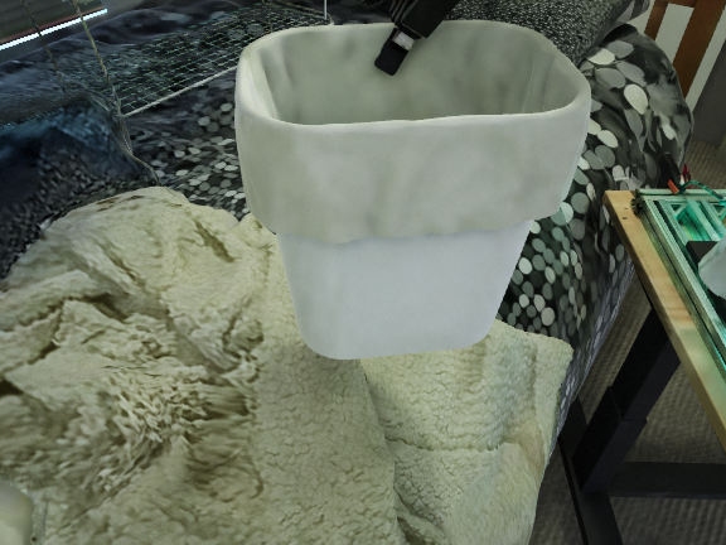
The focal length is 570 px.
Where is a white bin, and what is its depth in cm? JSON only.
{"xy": [393, 269], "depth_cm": 48.6}
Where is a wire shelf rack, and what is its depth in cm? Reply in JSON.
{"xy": [62, 72], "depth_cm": 111.1}
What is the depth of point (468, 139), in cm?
38.9
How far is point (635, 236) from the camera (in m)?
1.011
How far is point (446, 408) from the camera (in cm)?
78.1
